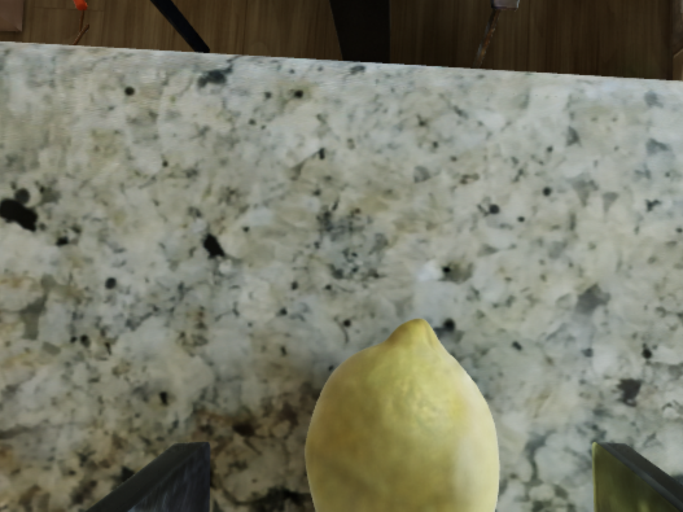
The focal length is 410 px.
For the TCP to aim directly at the spot at (74, 384), the required in-plane correction is 12.3 cm left and 0.8 cm up.
Along where the gripper points, the separation between its tips and the spot at (74, 384) is 5.0 cm.
